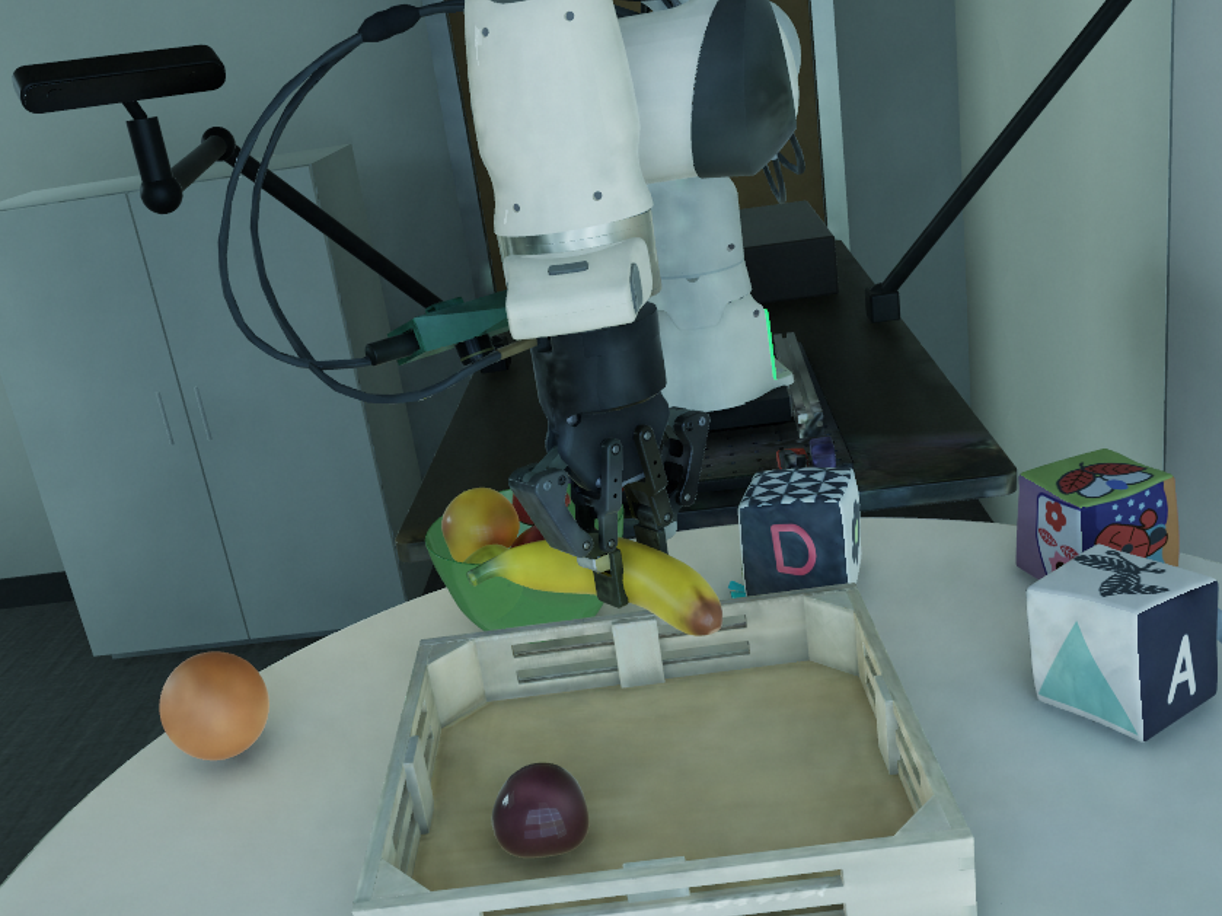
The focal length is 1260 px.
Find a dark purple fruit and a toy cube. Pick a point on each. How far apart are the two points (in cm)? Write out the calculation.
Dark purple fruit: pixel (551, 811), depth ≈ 68.3 cm
Toy cube: pixel (1129, 656), depth ≈ 71.2 cm
Difference across the image ≈ 33.6 cm
Depth difference = 71.2 - 68.3 = 2.9 cm
Distance = sqrt(difference across the image^2 + depth difference^2) = sqrt(33.6^2 + 2.9^2) = 33.7 cm
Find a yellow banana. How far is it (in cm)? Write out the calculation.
Location: (670, 590)
Edge pixels: (652, 612), (681, 561)
Apparent size = sqrt((681 - 652)^2 + (612 - 561)^2) = 59 px
True size ≈ 3.4 cm
Distance from the camera = focal length * true size / apparent size = 1260 * 3.4 / 59 = 72.6 cm
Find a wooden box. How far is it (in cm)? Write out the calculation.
Location: (701, 806)
Edge pixels: (374, 819), (933, 754)
Apparent size = sqrt((933 - 374)^2 + (819 - 754)^2) = 563 px
True size ≈ 29.9 cm
Distance from the camera = focal length * true size / apparent size = 1260 * 29.9 / 563 = 66.9 cm
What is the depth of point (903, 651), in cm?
86.7
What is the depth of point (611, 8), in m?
0.645
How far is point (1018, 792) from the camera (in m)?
0.706
